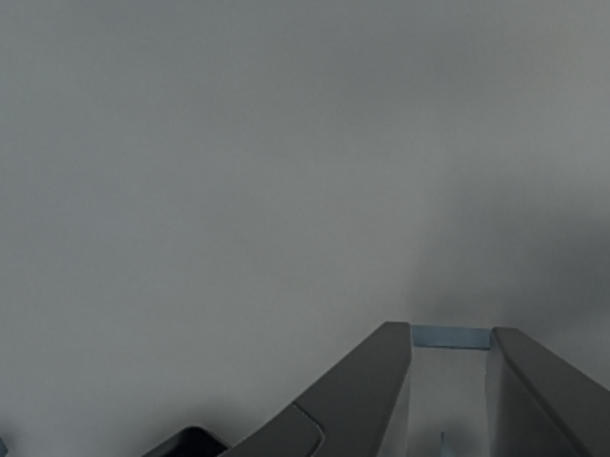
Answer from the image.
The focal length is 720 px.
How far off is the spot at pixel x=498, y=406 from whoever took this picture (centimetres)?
9.4 centimetres.

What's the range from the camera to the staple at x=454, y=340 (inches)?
4.1 inches.

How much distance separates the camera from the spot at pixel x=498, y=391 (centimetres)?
9.4 centimetres.

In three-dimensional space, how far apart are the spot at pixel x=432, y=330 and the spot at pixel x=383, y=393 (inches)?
1.2 inches.

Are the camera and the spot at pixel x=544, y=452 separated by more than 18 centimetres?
Nope.

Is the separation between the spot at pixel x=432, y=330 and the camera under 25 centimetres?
Yep.

